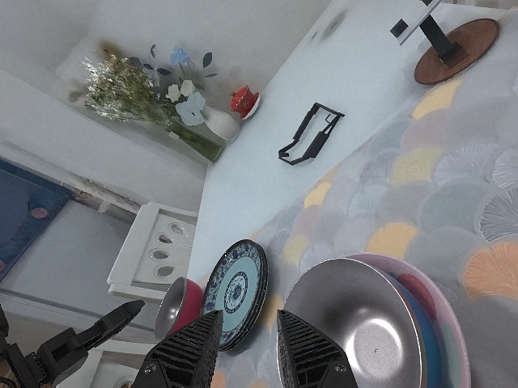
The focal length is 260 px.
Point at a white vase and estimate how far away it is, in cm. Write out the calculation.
Pixel: (228, 128)
Endpoints: (212, 131), (224, 112)
Size in the image = sqrt((224 - 212)^2 + (131 - 112)^2) = 22 px
True size: about 8.5 cm
Distance = focal length * true size / size in the image = 260 * 8.5 / 22 = 100.5 cm
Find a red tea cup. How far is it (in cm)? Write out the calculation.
Pixel: (249, 102)
Endpoints: (238, 113), (251, 92)
Size in the image = sqrt((251 - 238)^2 + (113 - 92)^2) = 25 px
True size: about 8.6 cm
Distance = focal length * true size / size in the image = 260 * 8.6 / 25 = 89.4 cm
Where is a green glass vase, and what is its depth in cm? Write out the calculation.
Pixel: (210, 149)
Endpoints: (167, 124), (220, 155)
Size in the image = sqrt((220 - 167)^2 + (155 - 124)^2) = 61 px
True size: about 22.5 cm
Distance = focal length * true size / size in the image = 260 * 22.5 / 61 = 95.9 cm
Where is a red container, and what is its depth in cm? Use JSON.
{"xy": [243, 90], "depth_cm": 91.6}
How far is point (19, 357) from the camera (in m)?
0.39
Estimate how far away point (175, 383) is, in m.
0.10
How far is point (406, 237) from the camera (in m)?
0.27
